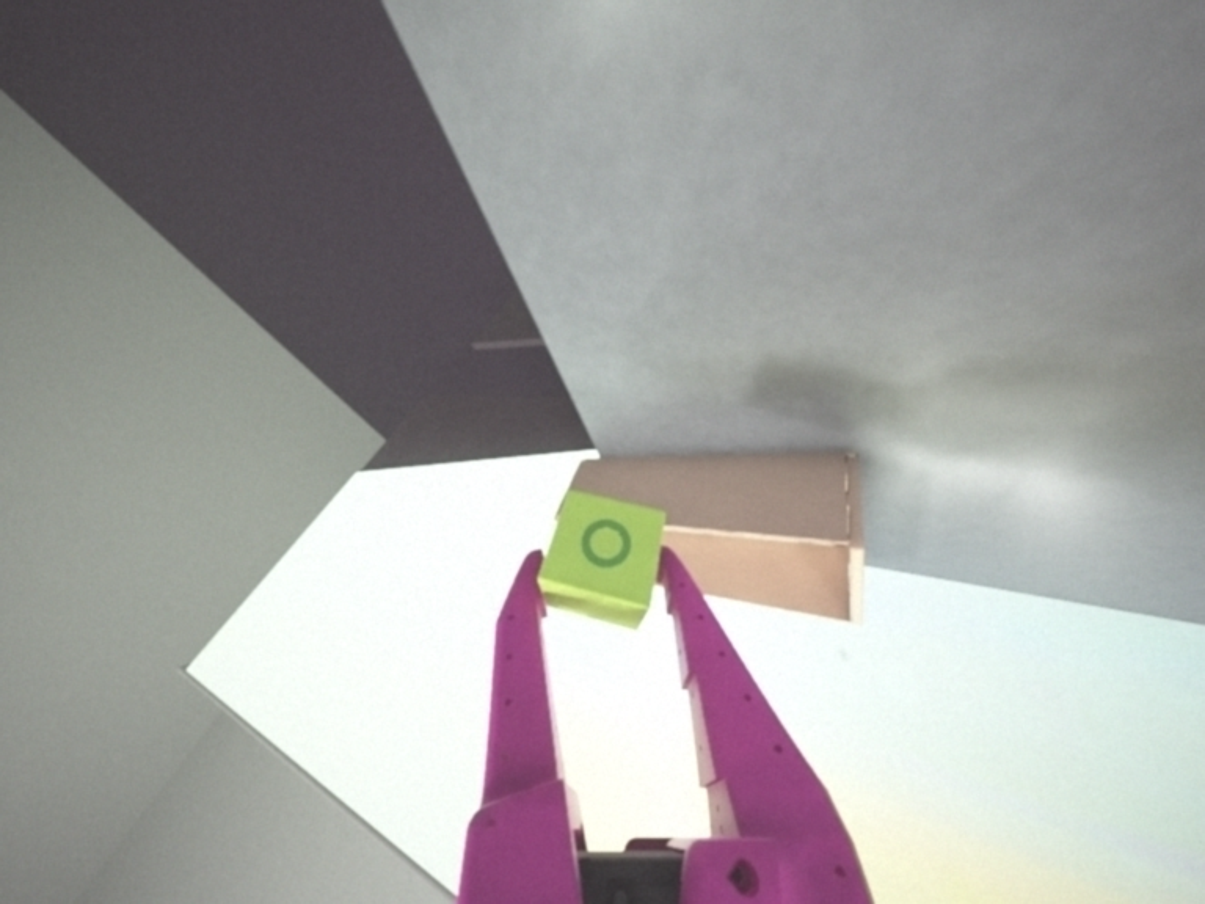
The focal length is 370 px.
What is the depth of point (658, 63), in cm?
9.7
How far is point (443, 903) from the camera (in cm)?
109.5
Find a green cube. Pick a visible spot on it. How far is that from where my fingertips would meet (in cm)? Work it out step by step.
Where the fingertips would meet: pixel (614, 552), depth ≈ 12.3 cm
Green cube: pixel (614, 542), depth ≈ 10.5 cm
Ahead = object depth − fingertip depth = 10.5 − 12.3 = -1.8 cm
Right of the fingertips ≈ 0.0 cm
Down from the fingertips ≈ -0.7 cm
Distance = √(ahead² + right² + down²) = √((-1.8)² + 0.0² + (-0.7)²) = 1.9 cm
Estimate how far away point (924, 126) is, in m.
0.090
